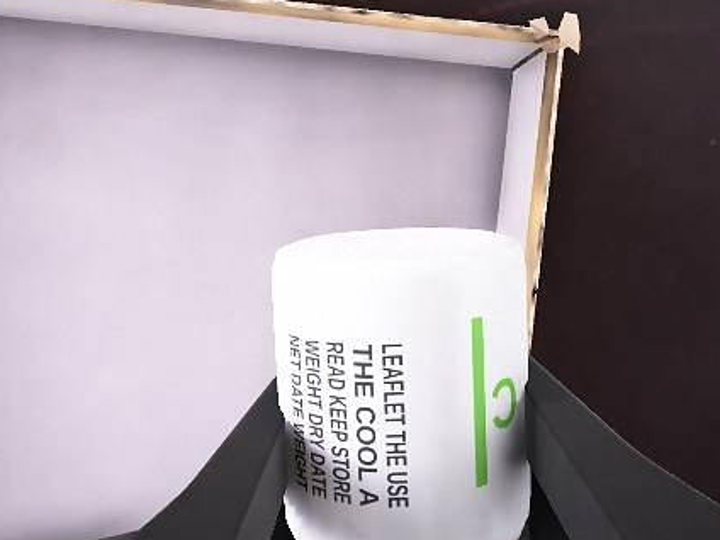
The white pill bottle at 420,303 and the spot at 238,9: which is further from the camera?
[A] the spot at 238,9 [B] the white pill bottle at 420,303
[A] the spot at 238,9
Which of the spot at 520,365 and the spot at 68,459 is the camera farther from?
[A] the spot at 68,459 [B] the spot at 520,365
[A] the spot at 68,459
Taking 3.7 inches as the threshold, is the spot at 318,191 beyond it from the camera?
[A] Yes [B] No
[A] Yes
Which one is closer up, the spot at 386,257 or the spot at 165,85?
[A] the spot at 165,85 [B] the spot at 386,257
[B] the spot at 386,257
